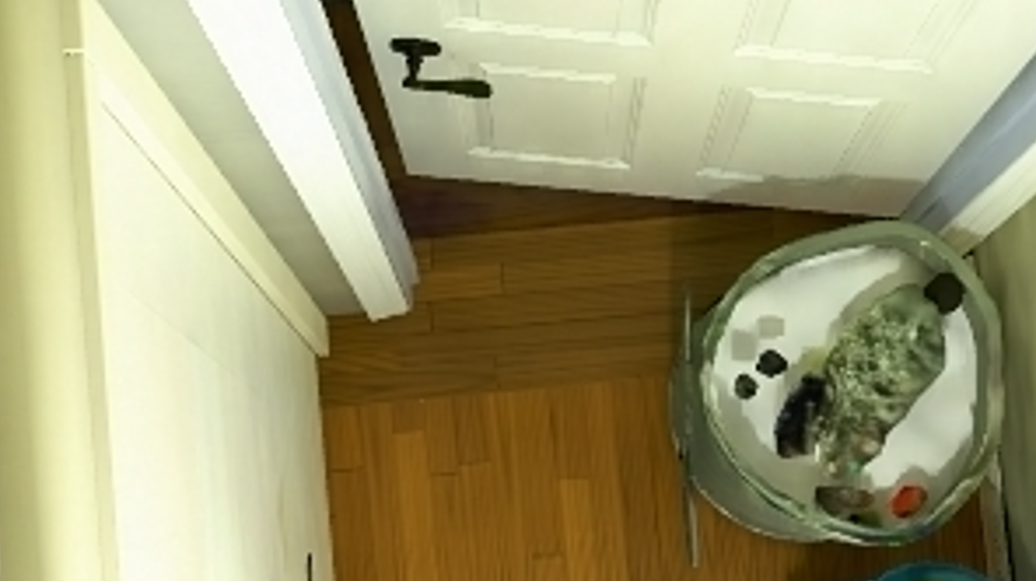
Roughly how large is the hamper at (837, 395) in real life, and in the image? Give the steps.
Physical span ≈ 44.2 cm
Opposite edges: (821, 235), (852, 542)
Span in the image = √((852 - 821)² + (542 - 235)²) = 309 px
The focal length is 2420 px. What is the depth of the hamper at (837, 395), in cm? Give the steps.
Distance = focal length × physical span / span in the image = 2420 × 44.2 / 309 = 346.2 cm
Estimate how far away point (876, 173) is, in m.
3.605
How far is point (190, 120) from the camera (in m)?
2.372
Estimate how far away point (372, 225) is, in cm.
306.5
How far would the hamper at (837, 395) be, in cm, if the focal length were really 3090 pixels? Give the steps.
Distance = focal length × physical span / span in the image = 3090 × 44.2 / 309 = 442.0 cm
